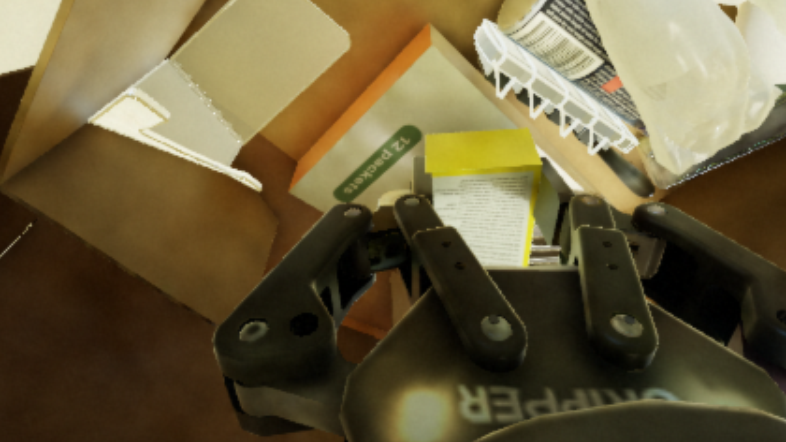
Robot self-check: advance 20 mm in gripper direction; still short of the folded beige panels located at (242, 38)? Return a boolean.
true
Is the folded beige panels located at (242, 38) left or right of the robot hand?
left
